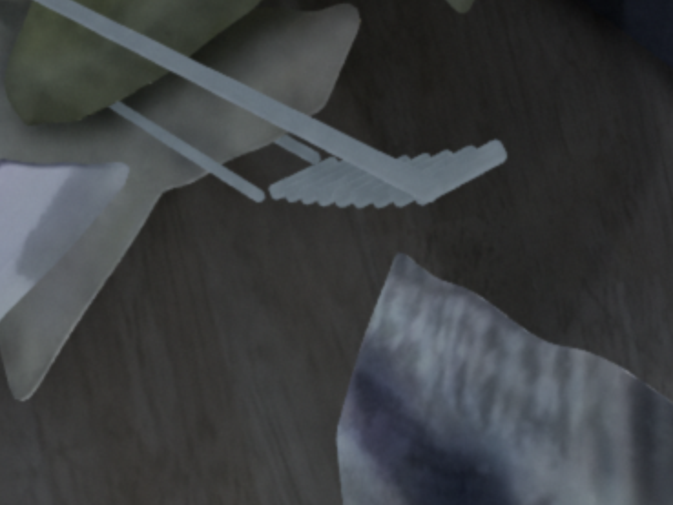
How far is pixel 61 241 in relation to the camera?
148 mm

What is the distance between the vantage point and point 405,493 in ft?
0.57

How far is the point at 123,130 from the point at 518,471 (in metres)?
0.15

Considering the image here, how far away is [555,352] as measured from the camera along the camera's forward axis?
14.8cm

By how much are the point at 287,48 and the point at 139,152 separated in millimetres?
51

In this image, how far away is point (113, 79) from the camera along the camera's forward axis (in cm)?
22.3

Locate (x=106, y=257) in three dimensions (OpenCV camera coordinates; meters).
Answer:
(-0.062, 0.002, 0.220)

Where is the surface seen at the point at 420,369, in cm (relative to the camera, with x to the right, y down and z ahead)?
(2.0, 2.7, 18.3)

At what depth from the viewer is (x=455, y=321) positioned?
0.18 meters

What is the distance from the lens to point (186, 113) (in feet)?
0.74

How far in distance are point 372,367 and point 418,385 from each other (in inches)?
0.61

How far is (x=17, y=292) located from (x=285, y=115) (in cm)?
5.8

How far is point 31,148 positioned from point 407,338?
0.407ft

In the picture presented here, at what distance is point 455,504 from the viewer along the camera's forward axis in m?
0.16

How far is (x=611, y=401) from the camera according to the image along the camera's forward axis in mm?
131

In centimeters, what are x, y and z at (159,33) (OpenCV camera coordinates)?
(-4.6, -5.6, 21.6)

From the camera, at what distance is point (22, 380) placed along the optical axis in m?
0.21

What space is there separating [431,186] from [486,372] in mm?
51
